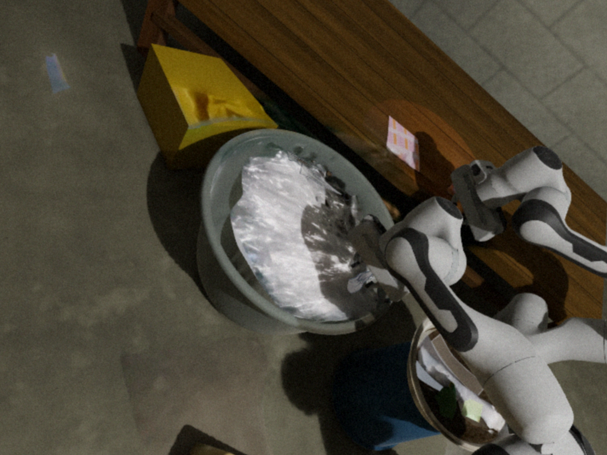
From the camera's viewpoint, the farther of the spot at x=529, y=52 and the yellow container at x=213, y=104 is the spot at x=529, y=52.
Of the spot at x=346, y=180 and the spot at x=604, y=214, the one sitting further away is the spot at x=604, y=214.
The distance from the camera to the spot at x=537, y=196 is 1.01 m.
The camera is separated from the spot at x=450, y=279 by 0.91 m.
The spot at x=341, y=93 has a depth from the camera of 1.36 m.
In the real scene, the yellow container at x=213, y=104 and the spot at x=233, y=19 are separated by 0.25 m, point to point.
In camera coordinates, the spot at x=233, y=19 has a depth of 1.28 m.
